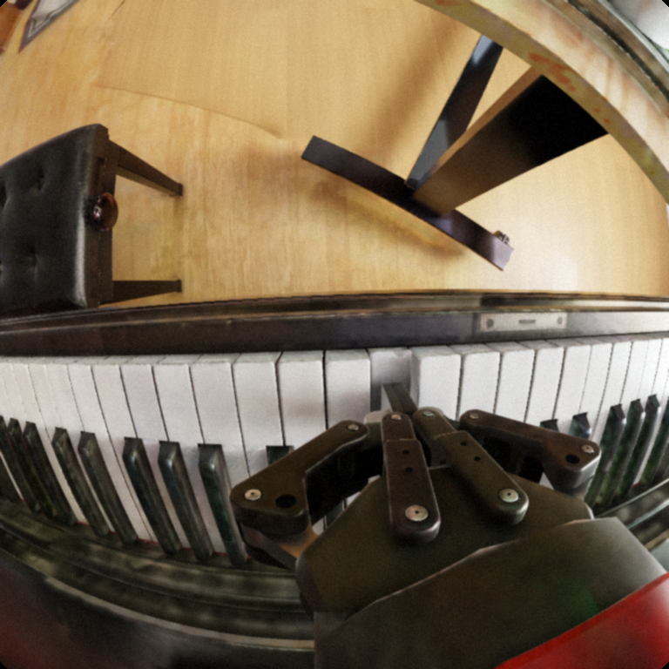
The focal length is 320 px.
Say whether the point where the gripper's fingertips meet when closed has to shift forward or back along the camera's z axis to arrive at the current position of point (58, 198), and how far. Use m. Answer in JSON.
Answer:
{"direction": "forward", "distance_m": 0.200}

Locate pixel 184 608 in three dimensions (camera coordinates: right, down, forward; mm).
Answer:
(-99, 180, 141)

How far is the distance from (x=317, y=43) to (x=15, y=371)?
116.0cm

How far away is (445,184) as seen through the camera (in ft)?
1.793

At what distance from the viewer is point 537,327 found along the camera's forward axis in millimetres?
172

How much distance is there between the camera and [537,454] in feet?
0.309

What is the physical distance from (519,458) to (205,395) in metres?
0.150

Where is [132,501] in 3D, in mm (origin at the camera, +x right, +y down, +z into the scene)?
(-144, 119, 178)

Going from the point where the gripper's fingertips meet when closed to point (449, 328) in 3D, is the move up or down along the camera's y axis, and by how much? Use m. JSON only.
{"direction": "up", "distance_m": 0.039}

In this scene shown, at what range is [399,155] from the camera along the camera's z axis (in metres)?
0.829

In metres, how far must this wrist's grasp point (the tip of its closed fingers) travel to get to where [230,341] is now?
0.093

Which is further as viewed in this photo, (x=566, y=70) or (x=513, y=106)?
(x=513, y=106)

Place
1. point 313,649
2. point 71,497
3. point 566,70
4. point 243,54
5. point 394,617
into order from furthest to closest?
point 243,54, point 71,497, point 566,70, point 313,649, point 394,617

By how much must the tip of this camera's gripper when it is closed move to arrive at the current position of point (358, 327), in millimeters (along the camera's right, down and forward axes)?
(-18, -39, 1)

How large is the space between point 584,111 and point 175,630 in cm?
51.3

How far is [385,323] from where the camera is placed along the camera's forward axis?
6.72 inches

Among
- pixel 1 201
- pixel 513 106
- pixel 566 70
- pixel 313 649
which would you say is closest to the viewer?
pixel 313 649

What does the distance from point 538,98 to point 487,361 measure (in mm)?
282

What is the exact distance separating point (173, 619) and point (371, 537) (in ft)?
0.604

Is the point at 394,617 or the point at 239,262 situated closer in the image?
the point at 394,617

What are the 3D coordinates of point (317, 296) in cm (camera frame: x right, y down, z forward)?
(-1.0, -2.3, 19.3)

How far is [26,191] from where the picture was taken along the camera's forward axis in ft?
1.191

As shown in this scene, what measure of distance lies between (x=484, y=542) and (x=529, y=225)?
1.075 metres

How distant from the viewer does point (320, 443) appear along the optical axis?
0.353 feet

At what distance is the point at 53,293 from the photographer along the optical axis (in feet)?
1.312

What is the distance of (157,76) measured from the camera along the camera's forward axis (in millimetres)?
750

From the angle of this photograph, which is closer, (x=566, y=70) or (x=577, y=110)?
(x=566, y=70)
